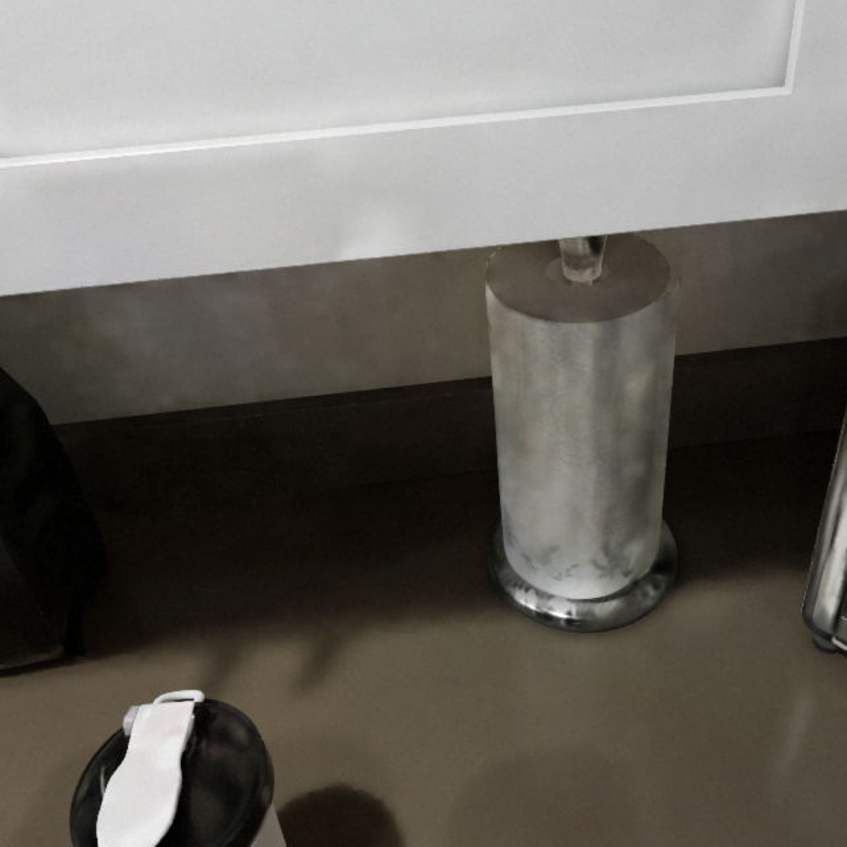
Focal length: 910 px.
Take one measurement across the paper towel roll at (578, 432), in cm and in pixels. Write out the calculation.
True size ~ 12.9 cm
Endpoints: (496, 434), (668, 431)
Size in pixels = sqrt((668 - 496)**2 + (434 - 431)**2) = 172 px
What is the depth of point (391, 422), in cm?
85.0
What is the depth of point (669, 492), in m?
0.865
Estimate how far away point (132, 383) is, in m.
0.813
